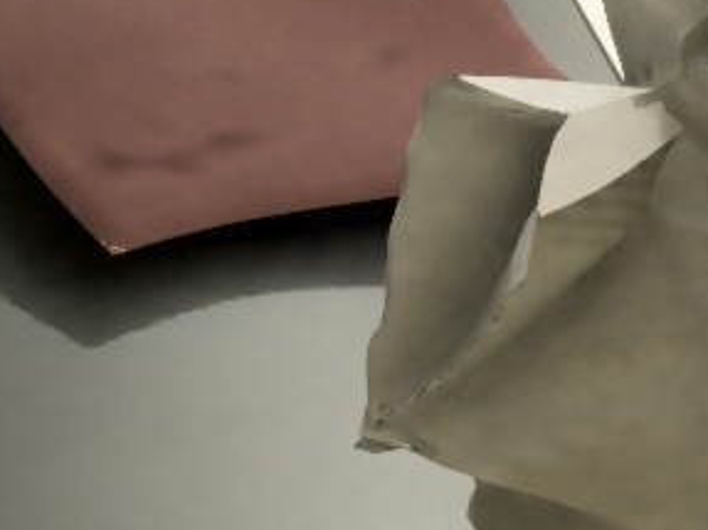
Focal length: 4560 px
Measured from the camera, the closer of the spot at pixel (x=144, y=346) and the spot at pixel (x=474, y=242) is the spot at pixel (x=474, y=242).
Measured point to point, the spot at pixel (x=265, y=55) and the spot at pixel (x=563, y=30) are 4.7 centimeters apart.
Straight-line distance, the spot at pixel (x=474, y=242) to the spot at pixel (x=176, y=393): 12.9 centimeters.
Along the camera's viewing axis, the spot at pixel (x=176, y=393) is 55.9 centimeters out.
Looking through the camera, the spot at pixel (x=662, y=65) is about 44.0 centimeters away.
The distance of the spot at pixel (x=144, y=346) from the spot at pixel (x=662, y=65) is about 13.9 centimeters.
